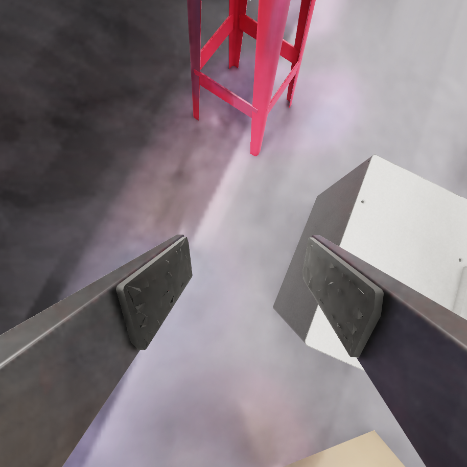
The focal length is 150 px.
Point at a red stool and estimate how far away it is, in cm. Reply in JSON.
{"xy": [265, 63], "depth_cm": 43.6}
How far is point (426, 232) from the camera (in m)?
0.41
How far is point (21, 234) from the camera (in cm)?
62.5
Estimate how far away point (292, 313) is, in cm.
45.7
